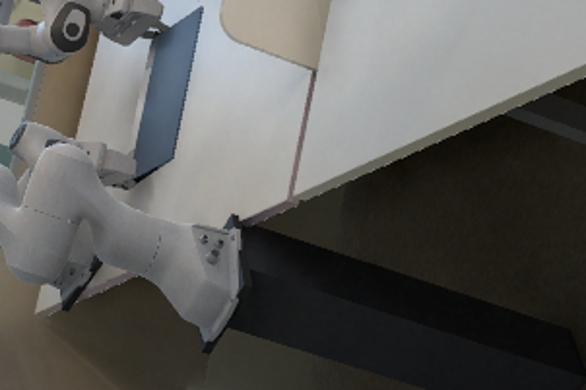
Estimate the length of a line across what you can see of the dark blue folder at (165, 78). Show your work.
Actual size ≈ 36.1 cm
Endpoints: (146, 176), (177, 21)
Apparent size = √((177 − 146)² + (176 − 21)²) = 158 px
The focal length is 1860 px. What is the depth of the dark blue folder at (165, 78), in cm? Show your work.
Distance = focal length × actual size ÷ apparent size = 1860 × 36.1 ÷ 158 = 425.0 cm
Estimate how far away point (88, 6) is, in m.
4.105
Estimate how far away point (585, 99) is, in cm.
388.5
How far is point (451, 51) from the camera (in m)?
2.824
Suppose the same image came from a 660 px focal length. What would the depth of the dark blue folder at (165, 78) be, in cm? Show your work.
Distance = focal length × actual size ÷ apparent size = 660 × 36.1 ÷ 158 = 150.8 cm
